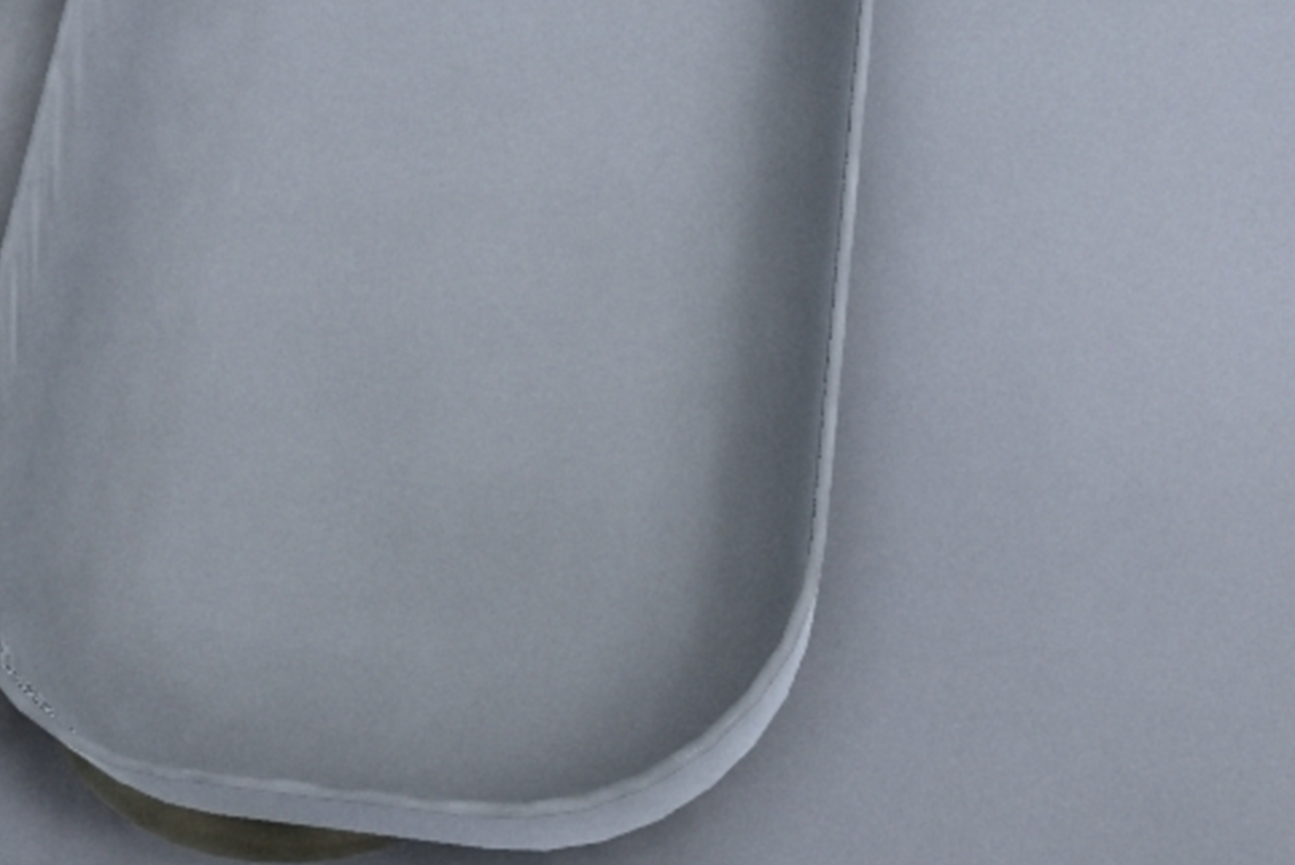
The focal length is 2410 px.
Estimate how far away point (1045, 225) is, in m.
0.25
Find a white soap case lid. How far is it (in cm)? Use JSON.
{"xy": [343, 257], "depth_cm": 25.6}
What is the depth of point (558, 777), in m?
0.23
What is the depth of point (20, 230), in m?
0.23
